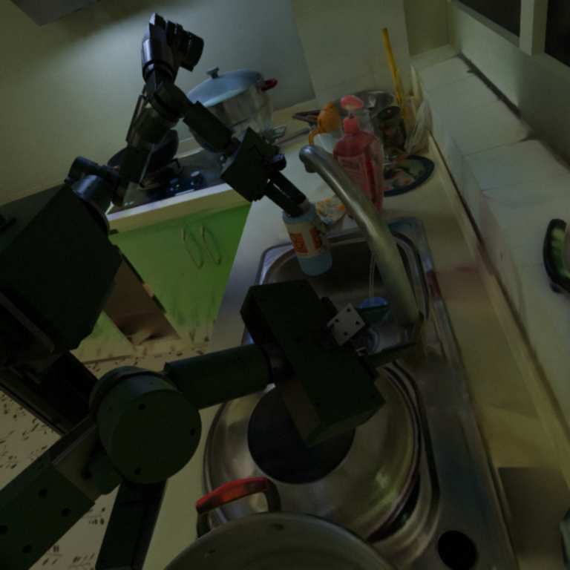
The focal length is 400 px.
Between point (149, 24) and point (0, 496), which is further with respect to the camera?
point (149, 24)

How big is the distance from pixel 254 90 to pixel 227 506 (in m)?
1.275

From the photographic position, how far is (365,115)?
109.6 cm

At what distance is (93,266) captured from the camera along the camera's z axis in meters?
0.813

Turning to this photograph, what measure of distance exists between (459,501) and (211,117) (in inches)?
26.38

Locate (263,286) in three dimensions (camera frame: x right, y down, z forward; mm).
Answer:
(-21, 1, 408)

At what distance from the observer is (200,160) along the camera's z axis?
169.2 centimetres

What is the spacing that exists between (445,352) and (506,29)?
0.705 meters

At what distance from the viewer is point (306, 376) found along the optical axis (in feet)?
1.143

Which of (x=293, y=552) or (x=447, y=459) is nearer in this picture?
(x=293, y=552)

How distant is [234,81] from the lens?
4.479 ft

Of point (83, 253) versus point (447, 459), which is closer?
point (447, 459)

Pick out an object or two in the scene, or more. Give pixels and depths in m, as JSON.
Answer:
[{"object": "faucet", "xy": [380, 231], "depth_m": 0.509}]

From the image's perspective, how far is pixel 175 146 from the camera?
159.7 centimetres

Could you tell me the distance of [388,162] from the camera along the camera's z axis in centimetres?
109.3

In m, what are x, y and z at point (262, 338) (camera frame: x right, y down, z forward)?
(-0.022, 0.052, 0.392)

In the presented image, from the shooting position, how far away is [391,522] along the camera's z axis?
48.1 centimetres

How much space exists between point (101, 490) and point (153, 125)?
615 millimetres
